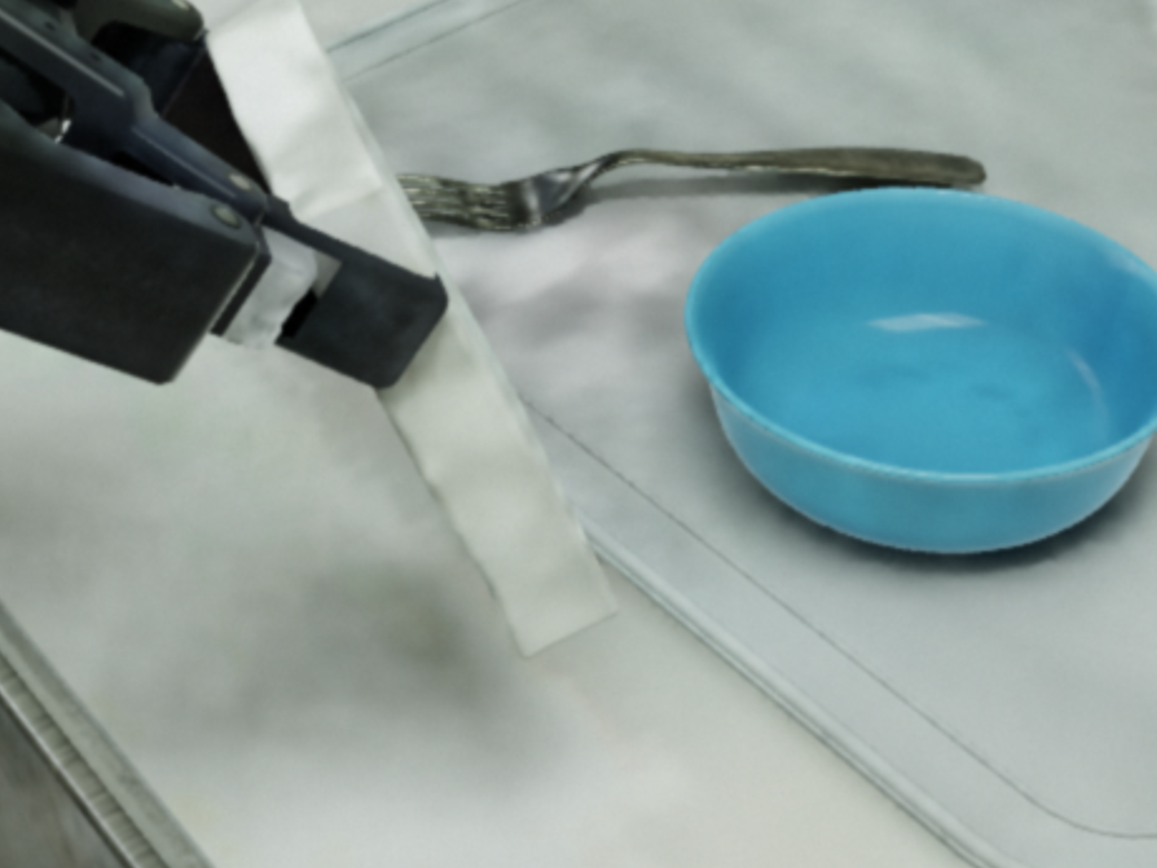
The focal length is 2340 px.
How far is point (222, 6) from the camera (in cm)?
78.5
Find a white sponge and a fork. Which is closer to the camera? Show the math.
White sponge: pixel (484, 481), depth ≈ 41.9 cm
Fork: pixel (559, 192), depth ≈ 66.2 cm
Depths: 41.9 < 66.2
Answer: white sponge
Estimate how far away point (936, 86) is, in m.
0.721
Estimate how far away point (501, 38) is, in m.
0.754
